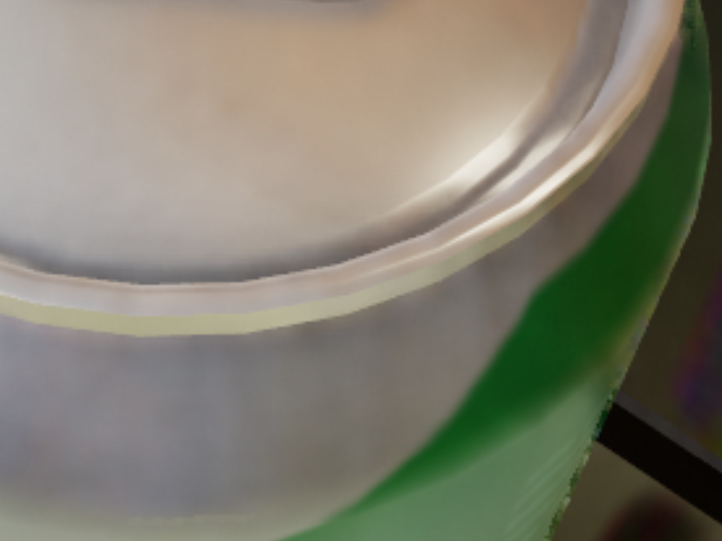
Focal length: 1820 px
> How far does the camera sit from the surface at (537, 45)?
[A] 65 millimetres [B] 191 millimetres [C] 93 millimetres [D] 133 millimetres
C
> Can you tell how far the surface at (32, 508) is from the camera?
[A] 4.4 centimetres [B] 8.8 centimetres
B
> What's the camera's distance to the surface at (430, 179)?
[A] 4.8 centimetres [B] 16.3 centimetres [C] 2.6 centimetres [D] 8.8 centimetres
D
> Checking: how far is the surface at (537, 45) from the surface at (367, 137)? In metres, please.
0.011 metres
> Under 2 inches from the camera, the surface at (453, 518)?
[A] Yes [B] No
B
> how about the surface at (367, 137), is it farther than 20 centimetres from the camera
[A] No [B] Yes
A
